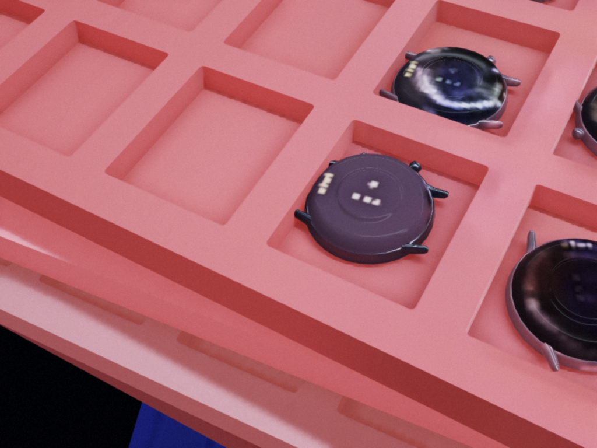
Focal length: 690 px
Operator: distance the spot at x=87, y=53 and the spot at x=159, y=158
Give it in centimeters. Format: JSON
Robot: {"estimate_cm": 7.5}
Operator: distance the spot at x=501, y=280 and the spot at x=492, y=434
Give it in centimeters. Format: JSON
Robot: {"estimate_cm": 4.8}
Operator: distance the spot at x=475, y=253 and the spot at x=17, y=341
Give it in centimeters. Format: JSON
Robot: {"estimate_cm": 60.6}
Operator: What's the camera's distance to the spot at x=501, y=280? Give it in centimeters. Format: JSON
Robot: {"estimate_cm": 22.2}
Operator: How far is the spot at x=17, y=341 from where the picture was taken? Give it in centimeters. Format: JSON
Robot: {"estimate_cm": 70.4}
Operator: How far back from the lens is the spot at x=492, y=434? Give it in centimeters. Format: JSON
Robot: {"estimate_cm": 20.2}
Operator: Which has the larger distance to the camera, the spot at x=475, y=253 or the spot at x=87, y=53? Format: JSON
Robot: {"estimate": "spot at x=87, y=53"}
